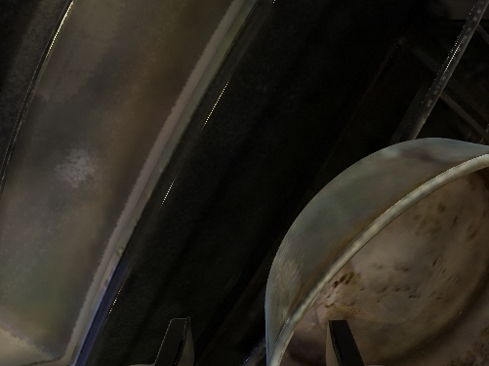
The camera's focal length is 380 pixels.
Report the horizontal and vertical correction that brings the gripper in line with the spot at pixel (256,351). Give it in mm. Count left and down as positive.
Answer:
2, 37
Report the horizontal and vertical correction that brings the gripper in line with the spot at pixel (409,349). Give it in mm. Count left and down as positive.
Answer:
-91, 57
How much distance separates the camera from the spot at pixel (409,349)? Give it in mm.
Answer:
200
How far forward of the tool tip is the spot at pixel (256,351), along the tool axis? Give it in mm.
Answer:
33
